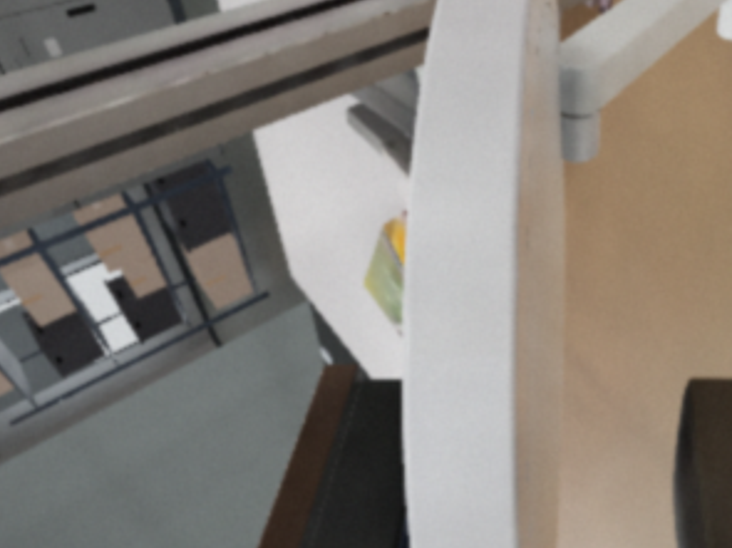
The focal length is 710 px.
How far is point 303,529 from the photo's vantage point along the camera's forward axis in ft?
0.289

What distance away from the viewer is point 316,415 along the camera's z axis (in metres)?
0.099

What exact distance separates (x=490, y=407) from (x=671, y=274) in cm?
47.8

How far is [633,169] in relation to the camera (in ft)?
1.561

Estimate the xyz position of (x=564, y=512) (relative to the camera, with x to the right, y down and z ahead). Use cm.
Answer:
(26.9, 31.8, 94.5)

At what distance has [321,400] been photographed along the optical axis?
101mm

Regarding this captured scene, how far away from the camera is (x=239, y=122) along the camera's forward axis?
35.0cm

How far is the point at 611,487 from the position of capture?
77.5 cm

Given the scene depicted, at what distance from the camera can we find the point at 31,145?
0.312 m

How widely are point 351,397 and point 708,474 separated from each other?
0.047 metres

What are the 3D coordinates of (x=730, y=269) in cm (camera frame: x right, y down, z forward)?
(24.3, -0.1, 43.4)

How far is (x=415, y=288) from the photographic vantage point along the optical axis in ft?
0.230

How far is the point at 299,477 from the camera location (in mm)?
93

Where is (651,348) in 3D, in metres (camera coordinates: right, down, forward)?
(0.240, 0.066, 0.568)
